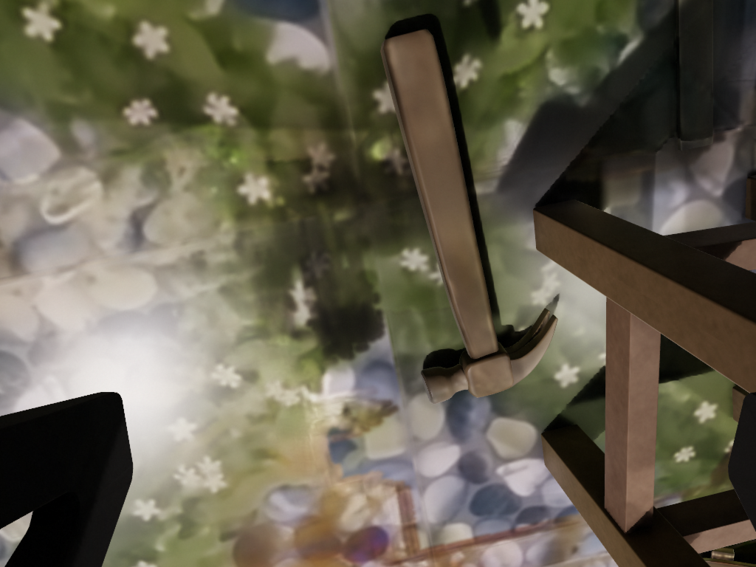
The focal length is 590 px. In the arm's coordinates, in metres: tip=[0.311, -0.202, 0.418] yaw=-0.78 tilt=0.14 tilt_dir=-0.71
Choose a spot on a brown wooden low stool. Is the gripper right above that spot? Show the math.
Brown wooden low stool: at (656, 284)
Where the gripper would land: (320, 150)
Gap right in the image ≈ 0.169 m
Gap up in the image ≈ -0.053 m
Image right, in the arm's axes = (cos(yaw), sin(yaw)) = (cos(-0.78), sin(-0.78)) = (0.711, -0.703)
Image up, in the arm's axes = (-sin(yaw), cos(yaw)) = (0.703, 0.711)
Move = gap right * image right + gap up * image up = 0.169 * (0.711, -0.703) + (-0.053) * (0.703, 0.711) = (0.083, -0.156) m
Goal = tip + move = (0.311, -0.202) + (0.083, -0.156) = (0.394, -0.358) m
Distance to move = sqrt(0.083^2 + (-0.156)^2) = 0.177 m
Lined up (within 0.02 m)? 0.177 >= 0.02, so no
